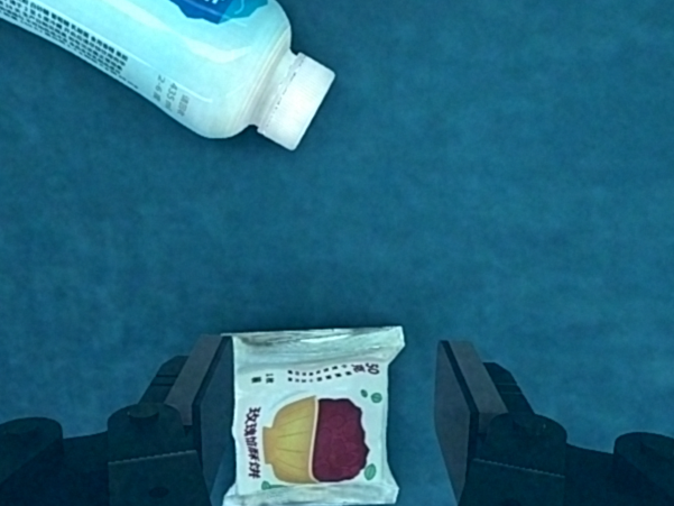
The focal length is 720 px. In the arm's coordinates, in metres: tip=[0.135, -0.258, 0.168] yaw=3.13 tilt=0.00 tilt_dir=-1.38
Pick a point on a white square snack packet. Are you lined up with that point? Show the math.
White square snack packet: pixel (289, 445)
Going straight down, the gripper lands at: (336, 201)
Error right in the picture ≈ -0.023 m
Error up in the picture ≈ -0.127 m
Picture right, in the arm's axes = (cos(yaw), sin(yaw)) = (cos(3.13), sin(3.13)) = (-1.000, 0.012)
Picture up, in the arm's axes = (-sin(yaw), cos(yaw)) = (-0.012, -1.000)
Move = error right × picture right + error up × picture up = -0.023 × (-1.000, 0.012) + (-0.127) × (-0.012, -1.000) = (0.025, 0.127) m
Goal = tip + move = (0.135, -0.258) + (0.025, 0.127) = (0.160, -0.131) m
Length of the move = √(0.025² + 0.127²) = 0.129 m
Lined up (within 0.02 m)? 0.129 ≥ 0.02, so no
